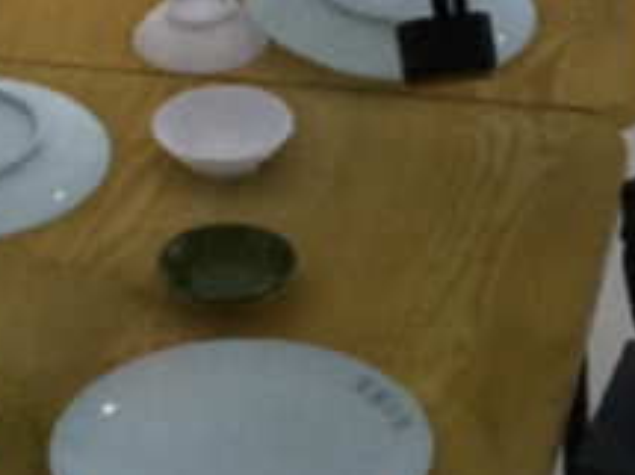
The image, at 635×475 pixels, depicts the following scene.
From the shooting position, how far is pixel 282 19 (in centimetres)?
338.2

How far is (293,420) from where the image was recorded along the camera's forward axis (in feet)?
9.904

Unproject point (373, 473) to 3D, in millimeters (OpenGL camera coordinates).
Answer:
(34, -143, -2964)

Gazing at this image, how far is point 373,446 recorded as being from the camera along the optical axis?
2.987 meters

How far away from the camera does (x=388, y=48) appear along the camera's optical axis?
3358 millimetres

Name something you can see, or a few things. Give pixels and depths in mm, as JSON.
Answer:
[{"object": "upright green bowl", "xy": [246, 264], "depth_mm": 3167}, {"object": "upright large white plate", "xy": [158, 452], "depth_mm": 2994}, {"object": "upright white bowl", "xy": [264, 122], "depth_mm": 3296}]

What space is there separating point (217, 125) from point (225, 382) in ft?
1.007

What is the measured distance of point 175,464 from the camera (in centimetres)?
298.5

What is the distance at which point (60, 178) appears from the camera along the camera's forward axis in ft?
10.680

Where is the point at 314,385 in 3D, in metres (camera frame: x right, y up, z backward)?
(-0.002, -0.091, -3.039)

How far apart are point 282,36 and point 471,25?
213 mm

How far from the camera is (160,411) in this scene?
302.4 cm

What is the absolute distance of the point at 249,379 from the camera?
304.7cm
